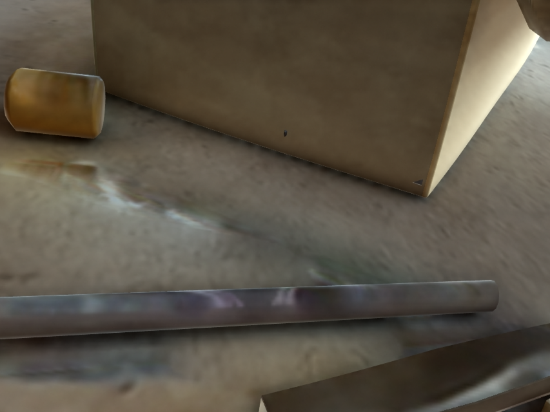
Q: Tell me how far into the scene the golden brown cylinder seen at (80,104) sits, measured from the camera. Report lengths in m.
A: 0.315
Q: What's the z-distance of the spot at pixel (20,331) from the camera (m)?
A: 0.216
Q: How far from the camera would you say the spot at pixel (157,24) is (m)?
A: 0.340
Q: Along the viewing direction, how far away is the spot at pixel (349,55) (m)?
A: 0.303
